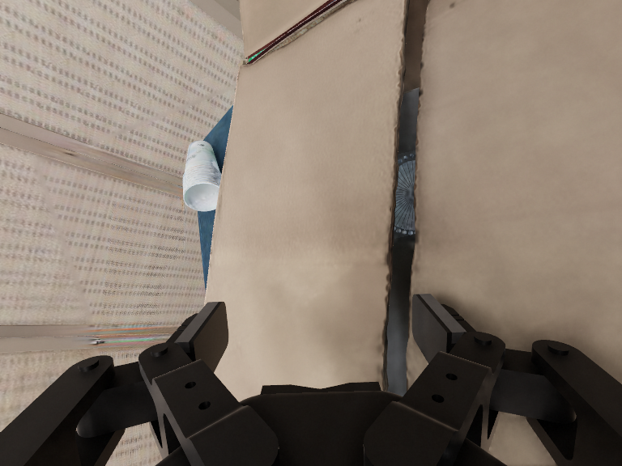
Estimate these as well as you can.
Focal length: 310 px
1. How far does pixel column 148, row 273 lie from the point of view of this shot?
a. 212.7 cm b. 97.7 cm
b.
2. How far does pixel column 315, row 296 lie from the point of view of this shot?
a. 8.9 cm b. 34.0 cm c. 66.6 cm d. 17.4 cm
d.
3. How far does pixel column 526, row 248 lie from the point of view of this shot?
a. 12.2 cm b. 20.4 cm
a.
4. How far does pixel column 491, row 103 lie from the point of view of this shot?
a. 27.1 cm b. 50.8 cm c. 14.5 cm
c.
5. How far does pixel column 339, row 148 lie from the point of view of this shot?
a. 6.7 cm b. 11.1 cm c. 18.4 cm d. 4.0 cm
c.
6. How far does pixel column 25, row 31 lie from the point of view of this shot?
a. 40.5 cm b. 27.8 cm c. 86.3 cm d. 59.1 cm
d.
7. Would you say pixel column 147, row 154 sits under 100 cm away from the camera?
a. No b. Yes
b.
8. Quick check: how far is pixel column 25, row 31 from pixel column 491, row 103?
a. 168.5 cm b. 338.7 cm c. 83.8 cm
c.
